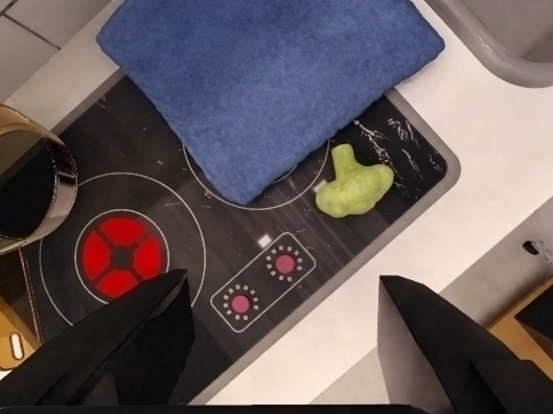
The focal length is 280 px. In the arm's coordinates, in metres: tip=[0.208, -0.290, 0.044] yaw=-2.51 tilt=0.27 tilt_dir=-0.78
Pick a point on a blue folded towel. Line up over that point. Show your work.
Blue folded towel: at (250, 15)
Where the gripper would land: (303, 254)
Error right in the image ≈ -0.029 m
Error up in the image ≈ 0.138 m
Image right, in the arm's axes = (cos(yaw), sin(yaw)) = (cos(-2.51), sin(-2.51)) = (-0.807, -0.590)
Image up, in the arm's axes = (-sin(yaw), cos(yaw)) = (0.590, -0.807)
Move = error right × image right + error up × image up = -0.029 × (-0.807, -0.590) + 0.138 × (0.590, -0.807) = (0.105, -0.094) m
Target = tip + move = (0.208, -0.290) + (0.105, -0.094) = (0.313, -0.384) m
Length of the move = √(0.105² + (-0.094)²) = 0.141 m
Lined up before the move (within 0.02 m)? 0.141 ≥ 0.02, so no
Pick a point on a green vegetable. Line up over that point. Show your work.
Green vegetable: at (348, 196)
Where the gripper would land: (303, 254)
Error right in the image ≈ 0.025 m
Error up in the image ≈ 0.035 m
Image right, in the arm's axes = (cos(yaw), sin(yaw)) = (cos(-2.51), sin(-2.51)) = (-0.807, -0.590)
Image up, in the arm's axes = (-sin(yaw), cos(yaw)) = (0.590, -0.807)
Move = error right × image right + error up × image up = 0.025 × (-0.807, -0.590) + 0.035 × (0.590, -0.807) = (0.000, -0.043) m
Target = tip + move = (0.208, -0.290) + (0.000, -0.043) = (0.208, -0.333) m
Length of the move = √(0.000² + (-0.043)²) = 0.043 m
Lined up before the move (within 0.02 m)? 0.043 ≥ 0.02, so no
